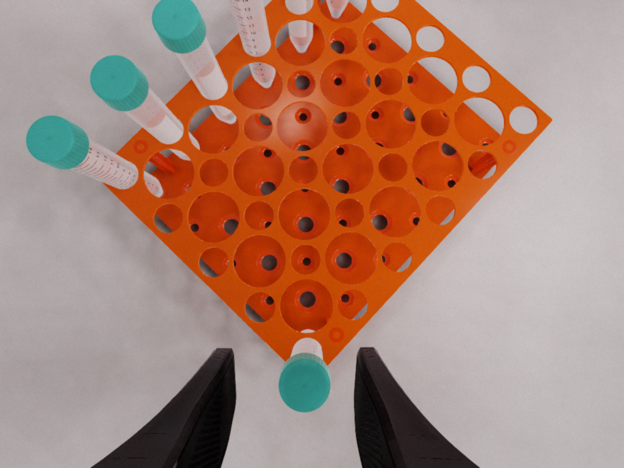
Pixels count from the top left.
Which lies at the greater depth: the green capped test tube seen at x=99, y=162 or the orange test tube rack seen at x=369, y=163?
The orange test tube rack
Checking: how far is the point at x=32, y=119 from my camera right now in centimetres?
Around 28.3 centimetres
What depth would a depth sensor at the camera report for the point at x=63, y=239 in centimetres?
Around 27.5 centimetres
Is it more than 10 centimetres from the camera to the point at x=288, y=204? True or false?
True
